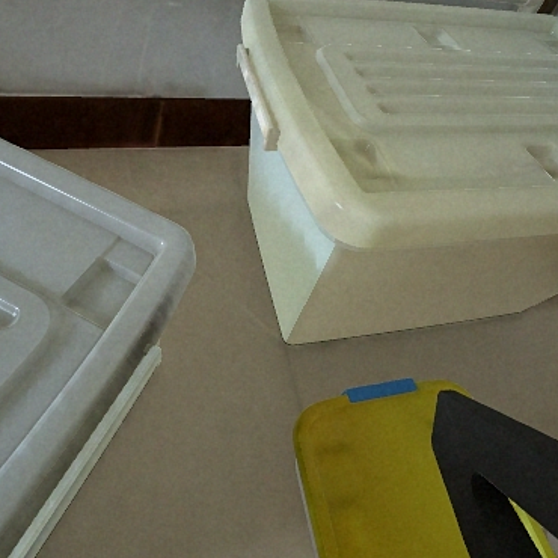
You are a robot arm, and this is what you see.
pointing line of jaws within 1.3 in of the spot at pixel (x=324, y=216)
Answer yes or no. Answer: No
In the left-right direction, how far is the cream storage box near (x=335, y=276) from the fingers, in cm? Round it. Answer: Right by 10 cm
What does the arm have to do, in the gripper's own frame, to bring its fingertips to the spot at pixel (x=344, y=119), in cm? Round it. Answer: Right by 11 cm, up by 5 cm, forward by 36 cm
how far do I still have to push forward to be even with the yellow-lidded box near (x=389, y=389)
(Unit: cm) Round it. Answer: Approximately 31 cm
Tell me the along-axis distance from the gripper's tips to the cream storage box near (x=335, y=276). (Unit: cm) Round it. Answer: Approximately 33 cm
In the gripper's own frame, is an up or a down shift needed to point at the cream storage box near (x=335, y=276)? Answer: Down
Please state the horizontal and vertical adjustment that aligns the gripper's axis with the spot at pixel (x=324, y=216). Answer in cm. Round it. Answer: Right by 7 cm, down by 2 cm
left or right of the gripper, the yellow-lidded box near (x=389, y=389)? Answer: Right
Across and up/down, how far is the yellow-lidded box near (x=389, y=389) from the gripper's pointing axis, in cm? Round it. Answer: Right by 16 cm, down by 24 cm
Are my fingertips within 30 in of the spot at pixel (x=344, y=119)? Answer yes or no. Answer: Yes
